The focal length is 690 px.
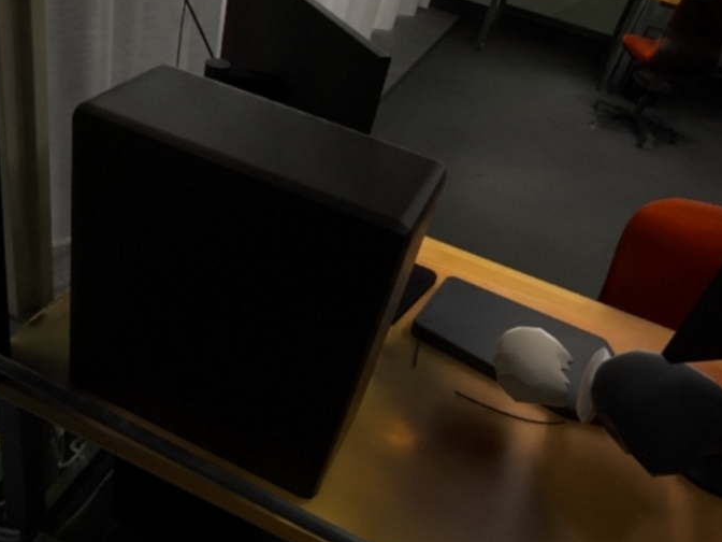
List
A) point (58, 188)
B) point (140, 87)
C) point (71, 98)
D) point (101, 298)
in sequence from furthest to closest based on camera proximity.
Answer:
point (58, 188), point (71, 98), point (101, 298), point (140, 87)

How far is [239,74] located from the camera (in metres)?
1.17

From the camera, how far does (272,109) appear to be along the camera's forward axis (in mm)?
927

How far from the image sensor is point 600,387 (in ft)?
3.84

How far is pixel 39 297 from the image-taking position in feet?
3.98

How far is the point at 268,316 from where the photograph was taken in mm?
877

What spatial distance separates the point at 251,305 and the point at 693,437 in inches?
27.29

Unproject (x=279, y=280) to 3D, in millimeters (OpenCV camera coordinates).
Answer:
(-101, 11, 840)

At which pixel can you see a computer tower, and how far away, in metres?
(175, 253), 0.874 metres

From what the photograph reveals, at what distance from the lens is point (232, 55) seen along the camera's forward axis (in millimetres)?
1397

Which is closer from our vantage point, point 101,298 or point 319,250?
point 319,250

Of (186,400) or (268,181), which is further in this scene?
(186,400)

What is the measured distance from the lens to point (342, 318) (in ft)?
2.75

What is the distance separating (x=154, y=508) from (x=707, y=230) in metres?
1.46

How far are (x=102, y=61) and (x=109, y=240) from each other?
1620 mm

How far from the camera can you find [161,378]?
1.01m

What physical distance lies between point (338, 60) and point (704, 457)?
0.97 m

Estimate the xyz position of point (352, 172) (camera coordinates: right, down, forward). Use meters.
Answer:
(-0.011, -0.120, 0.835)
